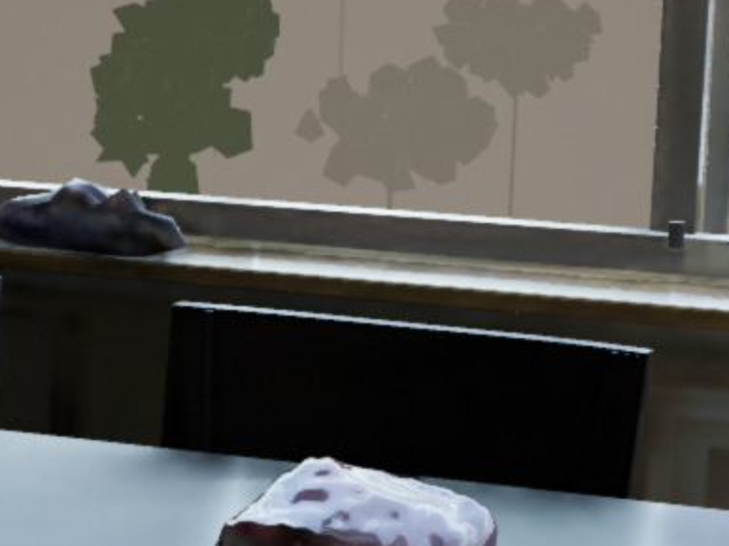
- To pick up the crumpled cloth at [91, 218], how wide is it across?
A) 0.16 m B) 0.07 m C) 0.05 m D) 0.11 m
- B)
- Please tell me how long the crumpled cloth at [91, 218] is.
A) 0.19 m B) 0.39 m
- A)
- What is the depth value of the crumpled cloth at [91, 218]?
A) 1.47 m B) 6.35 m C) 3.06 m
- C)
